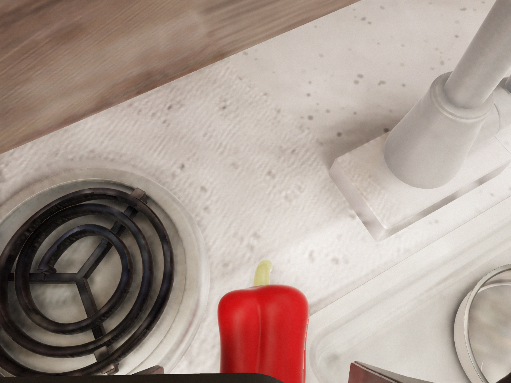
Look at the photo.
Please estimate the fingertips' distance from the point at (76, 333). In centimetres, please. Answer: about 10.6 centimetres
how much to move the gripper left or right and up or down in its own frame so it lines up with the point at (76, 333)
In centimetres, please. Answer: 8.8 centimetres to the left, 3.1 centimetres down
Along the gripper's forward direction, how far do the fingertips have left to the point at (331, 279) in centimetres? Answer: about 8.1 centimetres
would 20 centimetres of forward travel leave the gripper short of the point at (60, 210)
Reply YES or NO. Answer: NO
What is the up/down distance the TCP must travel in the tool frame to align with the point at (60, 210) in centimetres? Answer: 0.9 centimetres up
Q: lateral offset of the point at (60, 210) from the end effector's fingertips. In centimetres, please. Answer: 10.7 centimetres to the left
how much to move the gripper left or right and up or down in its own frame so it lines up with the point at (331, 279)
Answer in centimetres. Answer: 4.2 centimetres to the right, 2.3 centimetres down
